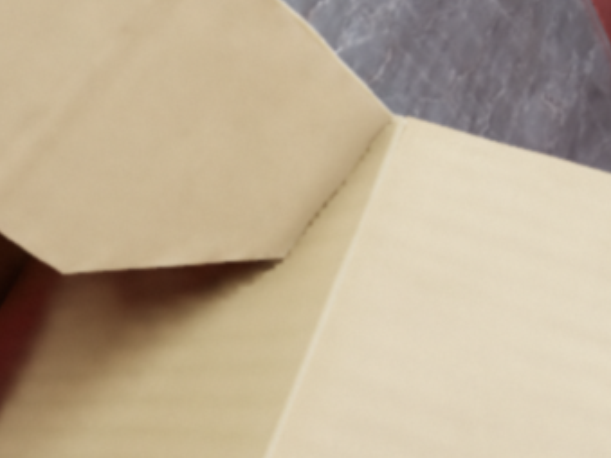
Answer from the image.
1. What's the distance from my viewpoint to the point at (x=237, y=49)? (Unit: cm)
Somewhere near 19.8 cm.
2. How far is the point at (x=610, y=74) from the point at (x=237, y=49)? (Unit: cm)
Estimated: 45.8 cm.
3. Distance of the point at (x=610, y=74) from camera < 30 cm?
No.
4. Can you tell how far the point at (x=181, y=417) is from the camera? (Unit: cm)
Somewhere near 20.6 cm.
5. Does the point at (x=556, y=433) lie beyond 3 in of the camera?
Yes.
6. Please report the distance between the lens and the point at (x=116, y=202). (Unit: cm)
Roughly 19.5 cm.
